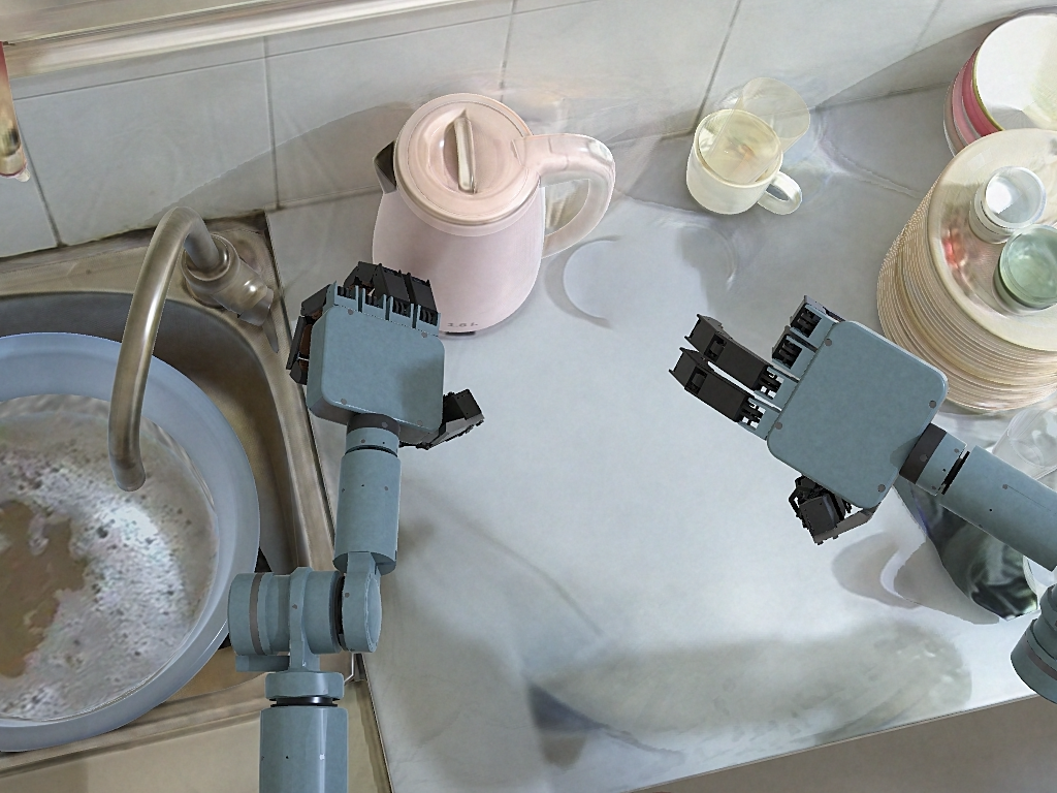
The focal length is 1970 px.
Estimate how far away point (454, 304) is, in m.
1.73
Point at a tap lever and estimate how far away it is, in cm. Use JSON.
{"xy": [263, 310], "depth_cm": 174.8}
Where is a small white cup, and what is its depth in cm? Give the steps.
Position in the image: (1010, 193)
Edge pixels: (980, 197), (1046, 197)
Size in the image = 1046 − 980 = 66 px
Real size ≈ 5.7 cm
Depth = focal length × real size ÷ size in the image = 1970 × 5.7 ÷ 66 = 170.1 cm
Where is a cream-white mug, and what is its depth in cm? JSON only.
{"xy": [708, 184], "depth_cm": 179.8}
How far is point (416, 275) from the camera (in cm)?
170.5
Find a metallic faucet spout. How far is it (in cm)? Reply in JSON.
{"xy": [181, 227], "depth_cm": 147.5}
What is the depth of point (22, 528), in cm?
182.3
